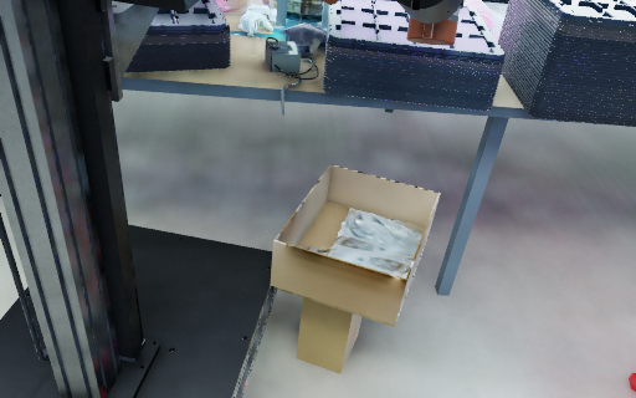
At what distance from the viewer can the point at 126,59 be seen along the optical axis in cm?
79.6

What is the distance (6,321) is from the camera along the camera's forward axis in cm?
114.2

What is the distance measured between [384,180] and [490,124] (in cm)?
32.6

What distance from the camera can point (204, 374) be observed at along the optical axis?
108.6 cm

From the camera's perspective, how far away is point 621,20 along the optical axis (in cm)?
111.5

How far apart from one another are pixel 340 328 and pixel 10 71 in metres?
1.036

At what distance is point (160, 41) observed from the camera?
3.951 feet

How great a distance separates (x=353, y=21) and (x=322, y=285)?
59.9cm

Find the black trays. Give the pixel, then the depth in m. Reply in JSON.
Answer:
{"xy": [559, 96], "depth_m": 1.206}

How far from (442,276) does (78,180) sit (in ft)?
4.205

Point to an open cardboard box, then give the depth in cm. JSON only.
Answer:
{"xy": [308, 266], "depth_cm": 119.9}

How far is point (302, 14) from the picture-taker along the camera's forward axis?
5.198 feet

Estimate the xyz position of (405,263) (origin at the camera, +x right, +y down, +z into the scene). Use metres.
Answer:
(0.212, 0.155, 1.335)

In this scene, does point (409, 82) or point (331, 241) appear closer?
point (409, 82)

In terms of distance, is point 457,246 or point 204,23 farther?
point 457,246

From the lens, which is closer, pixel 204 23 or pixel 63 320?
pixel 63 320

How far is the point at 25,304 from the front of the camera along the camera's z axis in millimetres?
923

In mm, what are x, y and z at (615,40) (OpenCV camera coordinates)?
(611, -325, 1134)

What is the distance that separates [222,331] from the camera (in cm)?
117.6
